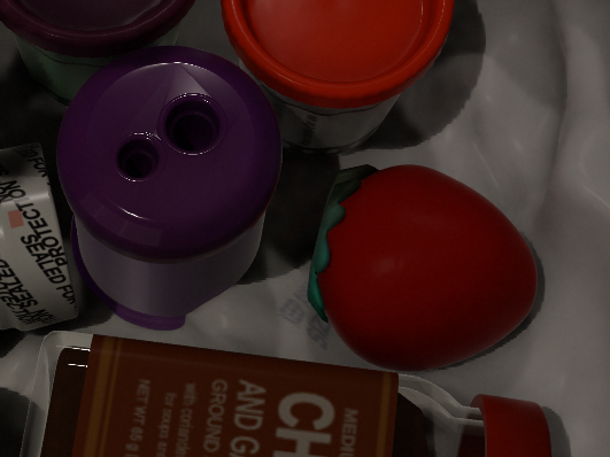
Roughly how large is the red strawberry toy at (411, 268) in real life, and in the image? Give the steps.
Physical size ≈ 5.1 cm
Edge pixels: (316, 245), (534, 299)
Size in the image = √((534 − 316)² + (299 − 245)²) = 225 px
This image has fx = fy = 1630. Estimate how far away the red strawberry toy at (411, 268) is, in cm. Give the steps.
Depth = focal length × physical size ÷ size in the image = 1630 × 5.1 ÷ 225 = 36.9 cm
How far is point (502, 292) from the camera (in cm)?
35.5
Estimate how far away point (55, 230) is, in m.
0.34
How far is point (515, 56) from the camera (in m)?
0.40
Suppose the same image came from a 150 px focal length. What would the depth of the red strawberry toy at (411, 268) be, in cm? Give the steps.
Depth = focal length × physical size ÷ size in the image = 150 × 5.1 ÷ 225 = 3.4 cm
